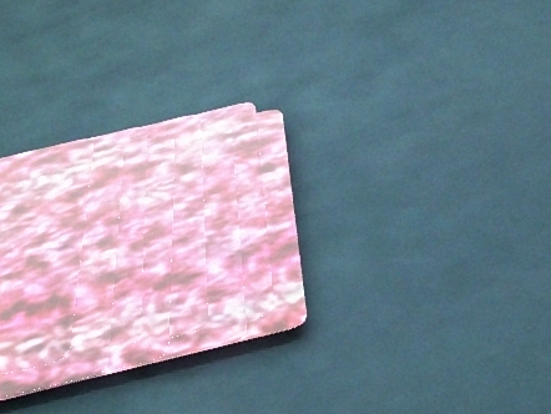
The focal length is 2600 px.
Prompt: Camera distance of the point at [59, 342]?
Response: 18.0 in

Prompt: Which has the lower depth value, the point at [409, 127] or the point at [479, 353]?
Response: the point at [479, 353]

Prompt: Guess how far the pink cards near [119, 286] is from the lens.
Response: 18.4 in

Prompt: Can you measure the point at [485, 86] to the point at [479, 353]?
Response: 3.8 in

